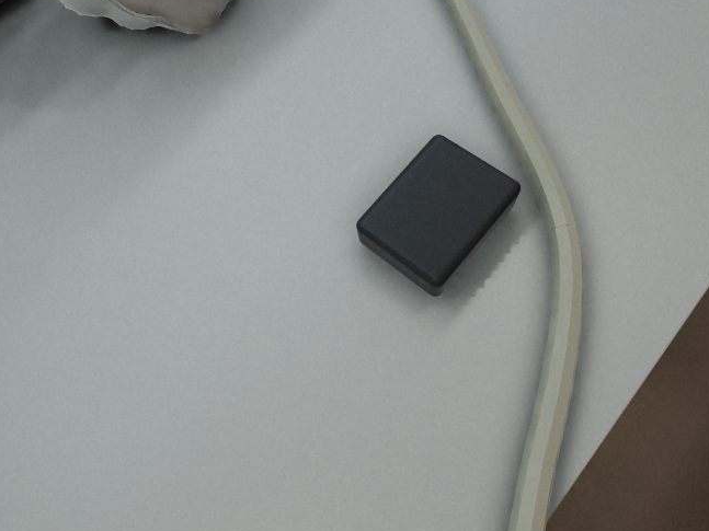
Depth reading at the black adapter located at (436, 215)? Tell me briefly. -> It's roughly 172 millimeters from the lens.
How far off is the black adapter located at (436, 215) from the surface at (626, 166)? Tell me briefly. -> Looks like 78 millimeters.
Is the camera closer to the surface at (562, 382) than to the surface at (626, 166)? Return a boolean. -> true
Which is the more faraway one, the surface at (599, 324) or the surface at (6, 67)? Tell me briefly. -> I'd go with the surface at (6, 67).
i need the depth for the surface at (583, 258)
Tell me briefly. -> Depth: 181 millimeters.
